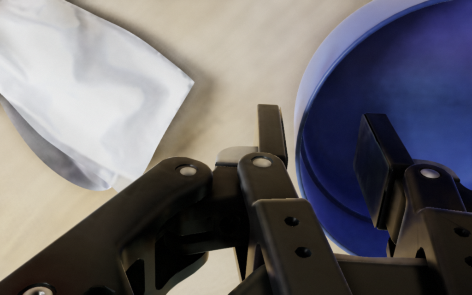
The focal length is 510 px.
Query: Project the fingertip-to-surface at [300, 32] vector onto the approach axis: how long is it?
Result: 4.9 centimeters.
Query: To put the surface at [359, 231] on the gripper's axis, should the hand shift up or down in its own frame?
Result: Down.
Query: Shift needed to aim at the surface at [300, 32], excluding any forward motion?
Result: Left 0.3 centimeters, up 2.2 centimeters.
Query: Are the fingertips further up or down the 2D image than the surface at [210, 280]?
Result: Up.
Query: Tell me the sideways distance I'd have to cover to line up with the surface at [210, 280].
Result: Left 4.2 centimeters.
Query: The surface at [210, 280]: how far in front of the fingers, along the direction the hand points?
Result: 4.5 centimeters.
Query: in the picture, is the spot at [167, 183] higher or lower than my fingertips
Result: Lower.
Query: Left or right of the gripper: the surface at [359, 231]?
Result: Right.
